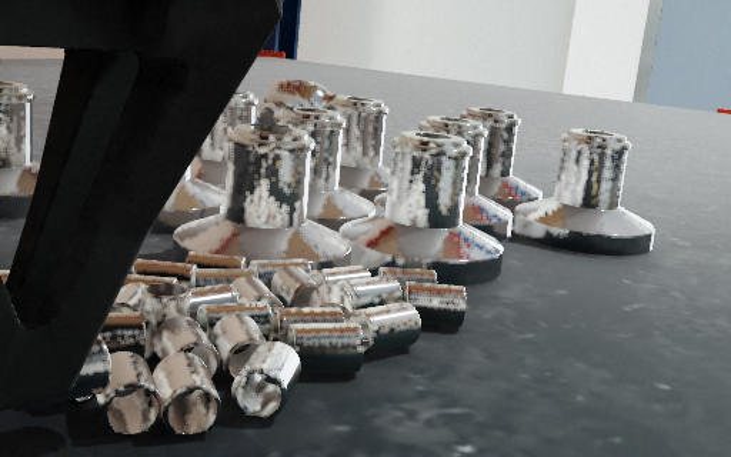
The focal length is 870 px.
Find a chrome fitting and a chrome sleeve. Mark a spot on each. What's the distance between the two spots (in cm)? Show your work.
Chrome fitting: at (577, 220), depth ~ 33.4 cm
Chrome sleeve: at (436, 309), depth ~ 23.1 cm
Difference across the image ~ 6.7 cm
Depth difference = 33.4 - 23.1 = 10.3 cm
Distance = sqrt(difference across the image**2 + depth difference**2) = sqrt(6.7**2 + 10.3**2) = 12.3 cm
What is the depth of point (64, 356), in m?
0.144
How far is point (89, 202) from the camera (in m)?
0.142
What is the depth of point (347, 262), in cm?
27.0
